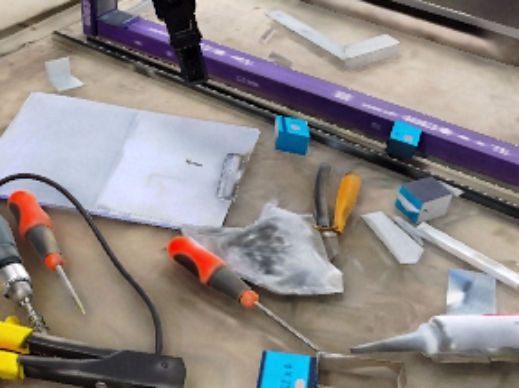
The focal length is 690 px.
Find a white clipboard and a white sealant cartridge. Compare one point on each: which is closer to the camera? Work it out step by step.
White clipboard: pixel (138, 183), depth ≈ 82.0 cm
White sealant cartridge: pixel (467, 340), depth ≈ 66.7 cm
Depths: 66.7 < 82.0
Answer: white sealant cartridge
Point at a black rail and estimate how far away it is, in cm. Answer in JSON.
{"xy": [375, 152], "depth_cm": 93.4}
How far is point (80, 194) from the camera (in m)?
0.797
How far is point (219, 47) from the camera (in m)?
1.055
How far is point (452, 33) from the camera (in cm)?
123.1
